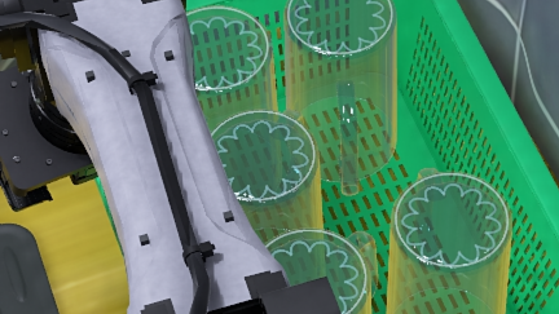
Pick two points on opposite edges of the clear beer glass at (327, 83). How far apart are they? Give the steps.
Real size ≈ 7.3 cm
Endpoints: (286, 85), (397, 82)
Size in pixels = sqrt((397 - 286)^2 + (85 - 82)^2) = 111 px
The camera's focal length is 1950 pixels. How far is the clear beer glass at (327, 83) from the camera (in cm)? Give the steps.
Distance from the camera = focal length * real size / size in pixels = 1950 * 7.3 / 111 = 128.2 cm
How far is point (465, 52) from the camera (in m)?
1.280
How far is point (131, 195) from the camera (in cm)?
77.0
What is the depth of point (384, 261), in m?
1.293
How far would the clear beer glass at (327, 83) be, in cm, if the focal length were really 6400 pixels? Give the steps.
Distance from the camera = focal length * real size / size in pixels = 6400 * 7.3 / 111 = 420.9 cm
